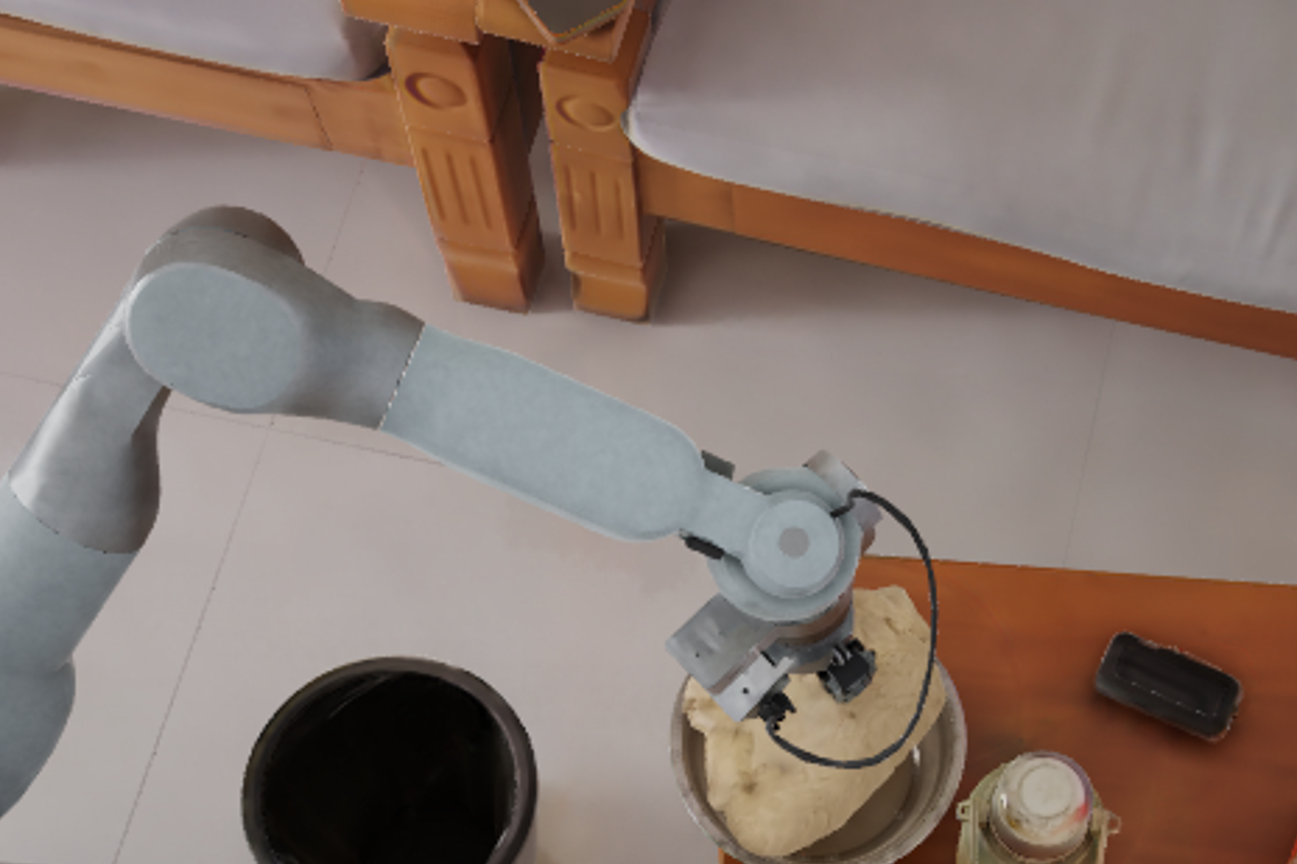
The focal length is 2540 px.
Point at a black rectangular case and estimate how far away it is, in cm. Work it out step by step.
Pixel: (1161, 694)
Endpoints: (1104, 656), (1237, 714)
Apparent span = sqrt((1237 - 1104)^2 + (714 - 656)^2) = 145 px
Physical span ≈ 11.2 cm
Distance = focal length * physical span / apparent span = 2540 * 11.2 / 145 = 196.2 cm
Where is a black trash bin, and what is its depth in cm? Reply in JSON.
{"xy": [412, 857], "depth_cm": 233.2}
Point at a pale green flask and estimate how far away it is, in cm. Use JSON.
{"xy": [985, 862], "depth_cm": 180.8}
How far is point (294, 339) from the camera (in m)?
1.419
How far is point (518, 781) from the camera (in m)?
2.118
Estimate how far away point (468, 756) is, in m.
2.237
